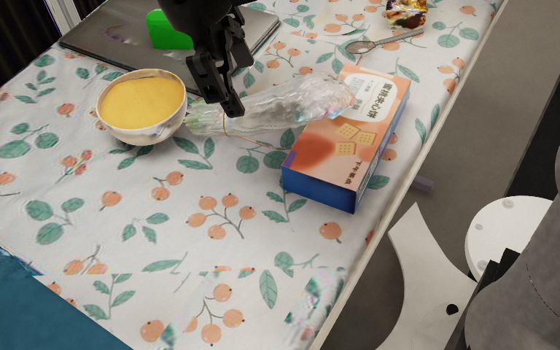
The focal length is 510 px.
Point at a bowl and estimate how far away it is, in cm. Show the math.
Position in the image: (151, 132)
Opposite edges: (99, 118), (186, 96)
Apparent size = sqrt((186 - 99)**2 + (118 - 96)**2) = 90 px
Physical size ~ 11.8 cm
Distance = focal length * physical size / apparent size = 510 * 11.8 / 90 = 66.9 cm
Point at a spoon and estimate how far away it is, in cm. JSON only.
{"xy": [352, 49], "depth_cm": 79.8}
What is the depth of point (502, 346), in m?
0.445
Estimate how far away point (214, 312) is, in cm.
54.1
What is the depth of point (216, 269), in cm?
57.3
